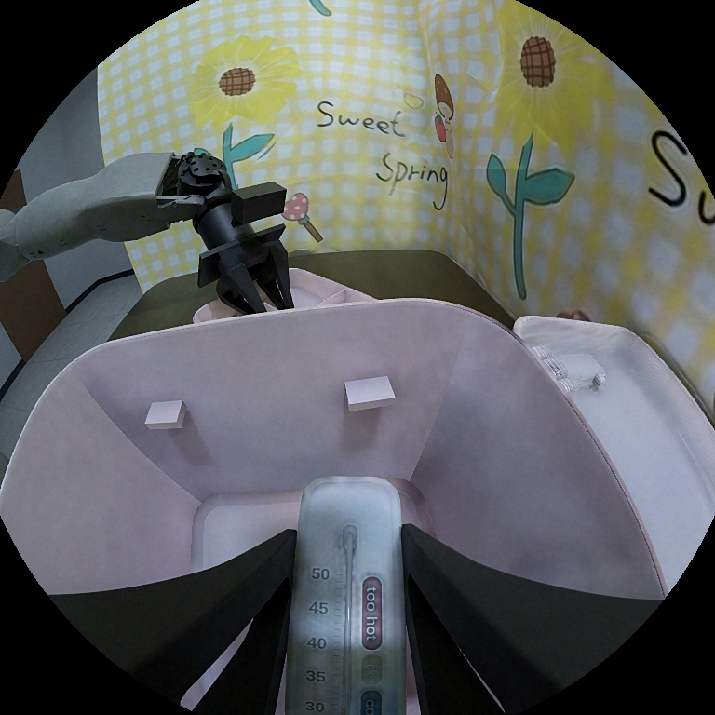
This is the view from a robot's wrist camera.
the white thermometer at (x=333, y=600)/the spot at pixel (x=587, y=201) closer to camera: The white thermometer at (x=333, y=600).
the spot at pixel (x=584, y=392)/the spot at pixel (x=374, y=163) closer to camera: The spot at pixel (x=584, y=392).
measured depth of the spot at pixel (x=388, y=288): 0.363m.
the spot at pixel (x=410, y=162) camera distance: 0.412m.
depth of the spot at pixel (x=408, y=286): 0.369m.
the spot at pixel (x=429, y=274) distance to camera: 0.403m.
